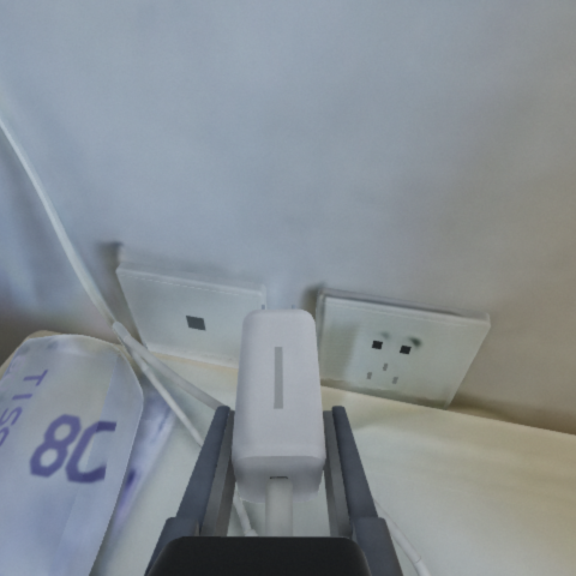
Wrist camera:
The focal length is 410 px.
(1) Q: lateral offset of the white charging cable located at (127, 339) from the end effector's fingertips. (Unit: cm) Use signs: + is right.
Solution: -6.7
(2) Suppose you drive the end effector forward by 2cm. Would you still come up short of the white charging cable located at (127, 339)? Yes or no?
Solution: Yes.
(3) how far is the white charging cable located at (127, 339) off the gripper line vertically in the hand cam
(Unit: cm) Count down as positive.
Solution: -1.5
